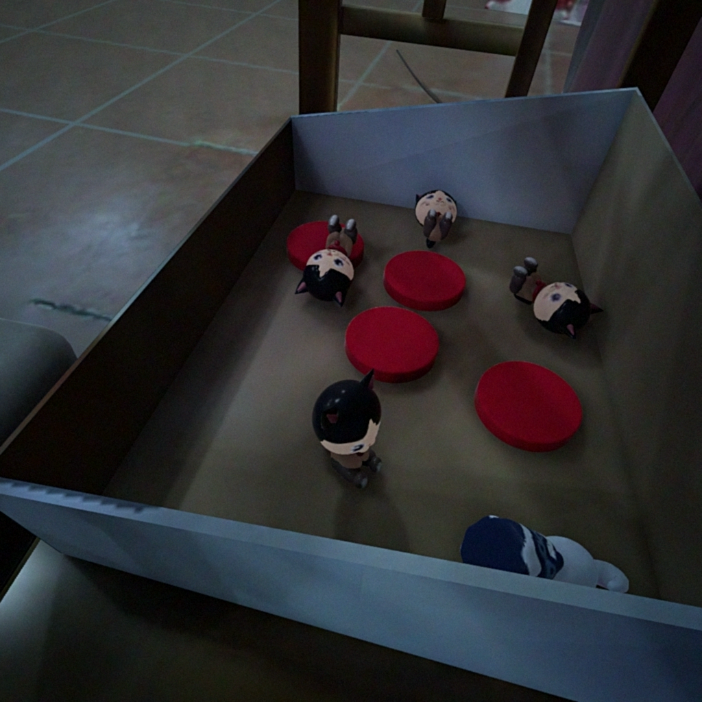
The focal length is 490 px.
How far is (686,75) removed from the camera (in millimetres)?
403

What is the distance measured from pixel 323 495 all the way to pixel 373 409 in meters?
0.043

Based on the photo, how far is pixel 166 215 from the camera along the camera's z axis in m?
0.965

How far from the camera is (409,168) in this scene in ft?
1.020

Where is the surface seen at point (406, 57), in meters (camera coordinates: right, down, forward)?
(0.196, -1.027, 1.723)

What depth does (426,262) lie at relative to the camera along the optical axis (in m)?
0.277

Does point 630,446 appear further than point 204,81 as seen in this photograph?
No

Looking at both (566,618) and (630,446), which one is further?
(630,446)

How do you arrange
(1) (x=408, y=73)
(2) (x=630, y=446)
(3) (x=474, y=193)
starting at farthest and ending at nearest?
(1) (x=408, y=73), (3) (x=474, y=193), (2) (x=630, y=446)

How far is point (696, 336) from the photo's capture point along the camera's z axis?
171mm

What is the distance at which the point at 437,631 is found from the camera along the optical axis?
0.132m

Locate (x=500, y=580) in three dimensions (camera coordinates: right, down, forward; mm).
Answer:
(31, 47, 102)

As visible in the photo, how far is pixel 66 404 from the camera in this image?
0.156m

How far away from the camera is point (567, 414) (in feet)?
0.687

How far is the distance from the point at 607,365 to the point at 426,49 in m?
1.934

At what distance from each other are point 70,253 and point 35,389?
50.3cm

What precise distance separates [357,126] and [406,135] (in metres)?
0.031
